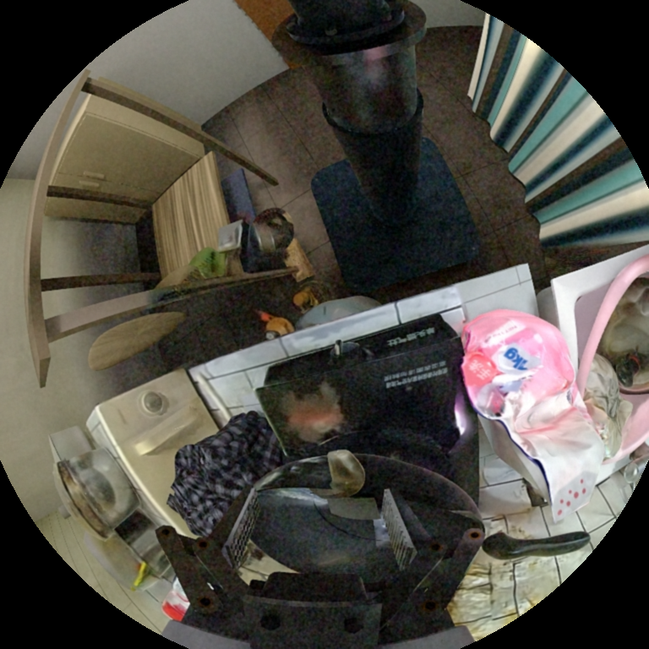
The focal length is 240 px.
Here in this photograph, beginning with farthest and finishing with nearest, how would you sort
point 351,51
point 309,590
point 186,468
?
point 186,468, point 351,51, point 309,590

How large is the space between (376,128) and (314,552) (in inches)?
25.53

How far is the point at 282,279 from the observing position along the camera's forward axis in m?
1.22

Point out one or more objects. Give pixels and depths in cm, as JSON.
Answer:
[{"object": "grey pot", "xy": [106, 482], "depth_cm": 25.8}, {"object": "black gas stove", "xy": [362, 395], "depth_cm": 29.5}]

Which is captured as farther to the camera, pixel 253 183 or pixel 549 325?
pixel 253 183

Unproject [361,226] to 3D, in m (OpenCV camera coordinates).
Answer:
(0.133, -0.353, 0.821)

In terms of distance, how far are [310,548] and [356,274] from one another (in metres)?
0.81

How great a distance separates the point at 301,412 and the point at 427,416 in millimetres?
172

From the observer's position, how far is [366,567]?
0.821ft

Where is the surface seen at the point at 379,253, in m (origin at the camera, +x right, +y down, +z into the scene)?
(0.193, -0.250, 0.819)

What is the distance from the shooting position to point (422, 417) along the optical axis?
274 millimetres

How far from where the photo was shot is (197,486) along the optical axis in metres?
0.27

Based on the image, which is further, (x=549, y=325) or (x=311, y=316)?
(x=311, y=316)

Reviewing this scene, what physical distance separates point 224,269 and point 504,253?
45.59 inches

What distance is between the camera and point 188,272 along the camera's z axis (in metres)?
0.66

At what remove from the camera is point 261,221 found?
0.85 m

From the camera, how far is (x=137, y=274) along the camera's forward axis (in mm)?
745

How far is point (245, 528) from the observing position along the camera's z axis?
3.64 inches
